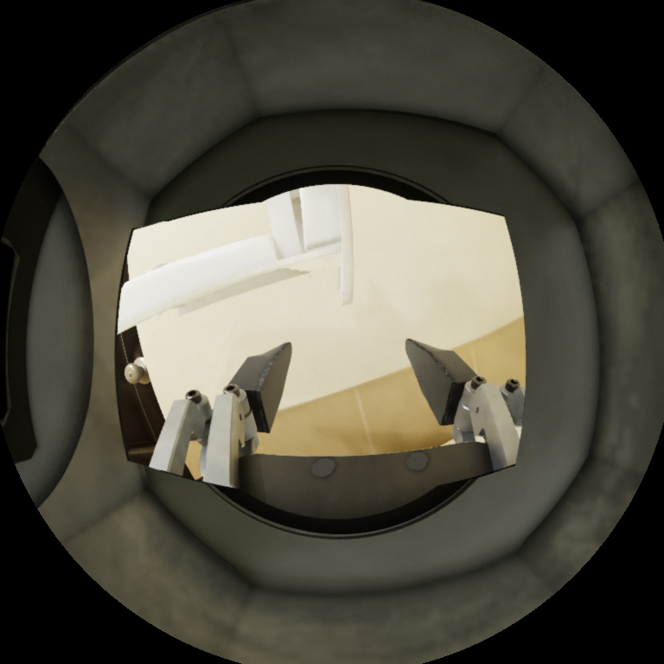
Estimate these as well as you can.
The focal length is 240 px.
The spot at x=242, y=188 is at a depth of 1.4 centimetres.
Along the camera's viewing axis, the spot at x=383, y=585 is 1.1 centimetres out.
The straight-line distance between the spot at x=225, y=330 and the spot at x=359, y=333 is 26.1 centimetres.
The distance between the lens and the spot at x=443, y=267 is 48.3 centimetres.
